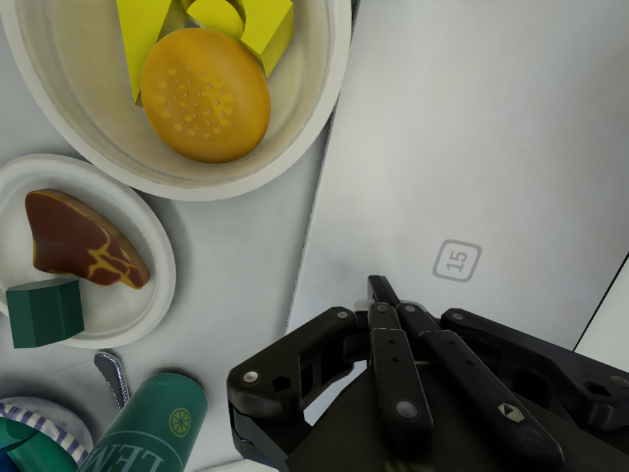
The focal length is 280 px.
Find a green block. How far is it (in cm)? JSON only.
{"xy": [46, 316], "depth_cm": 19.1}
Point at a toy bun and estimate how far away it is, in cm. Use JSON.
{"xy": [214, 123], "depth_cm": 15.0}
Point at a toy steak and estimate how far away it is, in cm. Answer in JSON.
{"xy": [87, 233], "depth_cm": 19.5}
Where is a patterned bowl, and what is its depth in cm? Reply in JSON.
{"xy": [48, 423], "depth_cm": 22.4}
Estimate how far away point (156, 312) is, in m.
0.215
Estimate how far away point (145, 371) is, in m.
0.251
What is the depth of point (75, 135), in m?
0.136
